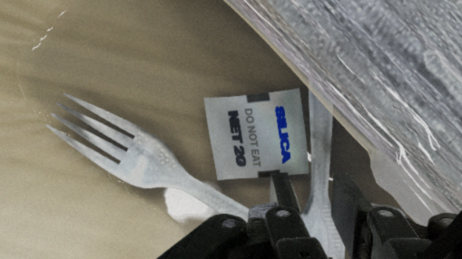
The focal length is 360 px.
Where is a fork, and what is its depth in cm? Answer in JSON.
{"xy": [161, 165], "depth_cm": 17.0}
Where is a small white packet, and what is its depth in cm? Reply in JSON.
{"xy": [277, 129], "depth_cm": 16.6}
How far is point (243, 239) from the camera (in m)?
0.115
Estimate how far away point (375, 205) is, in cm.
14.2
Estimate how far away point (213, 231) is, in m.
0.112
